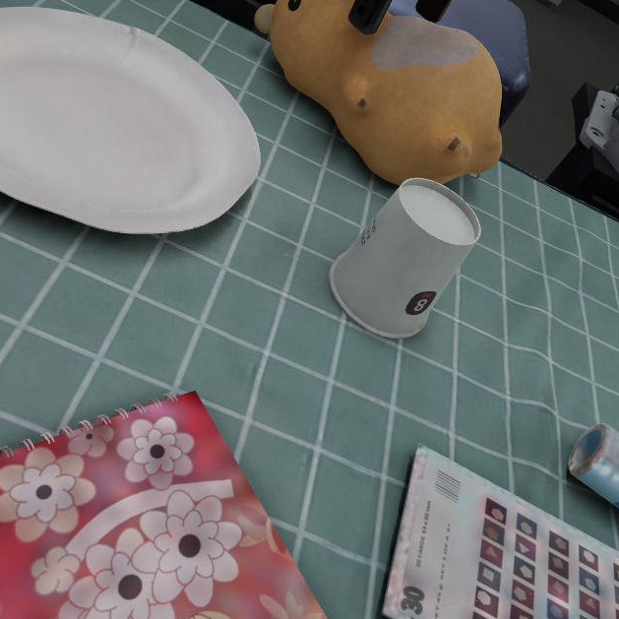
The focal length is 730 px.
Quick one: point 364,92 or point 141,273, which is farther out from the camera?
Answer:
Point 364,92
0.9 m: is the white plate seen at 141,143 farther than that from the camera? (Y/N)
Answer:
N
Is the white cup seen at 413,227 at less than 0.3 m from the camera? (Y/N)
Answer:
N
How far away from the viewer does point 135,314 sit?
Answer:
0.377 m
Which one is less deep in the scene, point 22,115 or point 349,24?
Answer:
Point 22,115
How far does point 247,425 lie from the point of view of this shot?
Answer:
0.362 m
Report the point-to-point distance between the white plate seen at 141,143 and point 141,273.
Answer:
0.109 m
